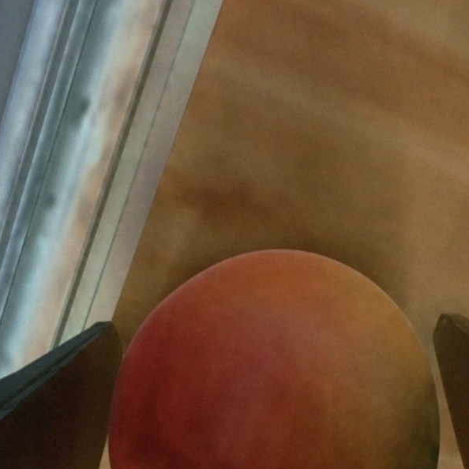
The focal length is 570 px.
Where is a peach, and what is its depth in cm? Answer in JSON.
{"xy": [201, 436], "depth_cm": 10.4}
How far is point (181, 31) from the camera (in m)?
0.20
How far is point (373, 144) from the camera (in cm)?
15.7
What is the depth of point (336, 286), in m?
0.12
